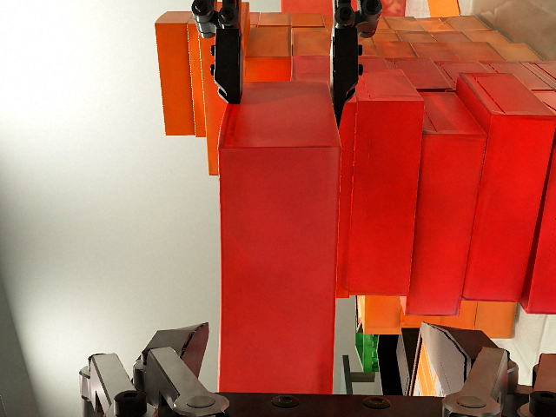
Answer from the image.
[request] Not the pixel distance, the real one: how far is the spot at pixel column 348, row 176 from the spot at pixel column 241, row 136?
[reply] Approximately 20.7 cm
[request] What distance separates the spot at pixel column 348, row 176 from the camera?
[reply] Approximately 44.7 cm
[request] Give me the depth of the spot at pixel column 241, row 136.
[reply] Approximately 25.0 cm
